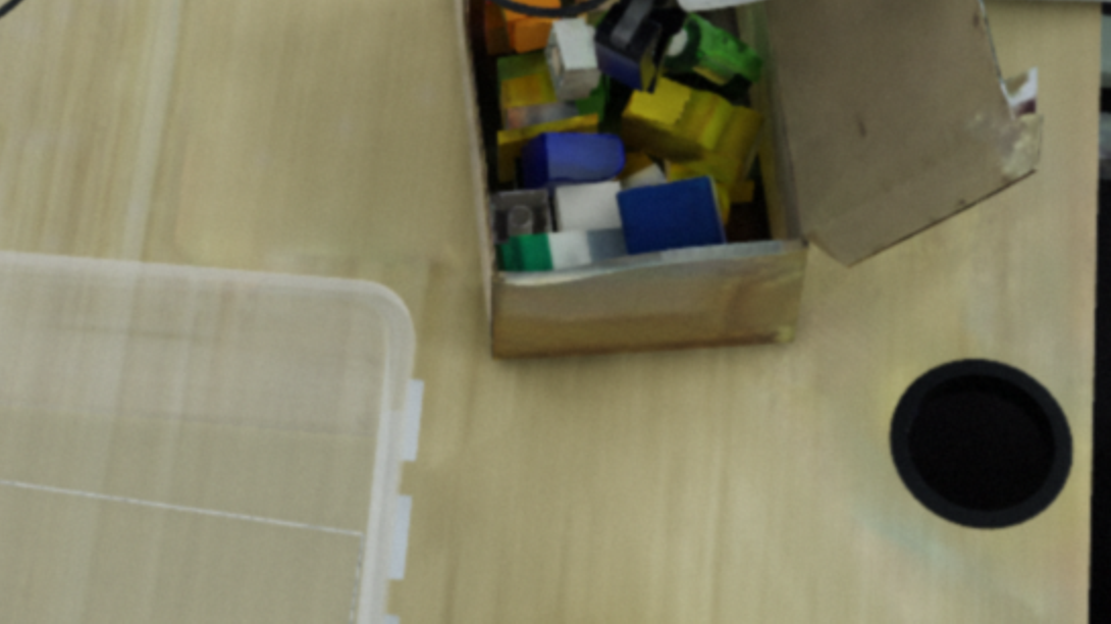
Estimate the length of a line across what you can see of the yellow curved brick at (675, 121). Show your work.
True size ≈ 7.4 cm
Endpoints: (627, 103), (757, 152)
Size in pixels = √((757 - 627)² + (152 - 103)²) = 139 px
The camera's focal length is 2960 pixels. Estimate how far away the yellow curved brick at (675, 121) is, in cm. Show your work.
Depth = focal length · true size / size in pixels = 2960 · 7.4 / 139 = 157.6 cm
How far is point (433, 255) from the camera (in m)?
1.608
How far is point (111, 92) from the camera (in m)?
1.664
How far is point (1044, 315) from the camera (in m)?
1.575
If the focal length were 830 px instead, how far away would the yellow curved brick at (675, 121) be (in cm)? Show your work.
Depth = focal length · true size / size in pixels = 830 · 7.4 / 139 = 44.2 cm
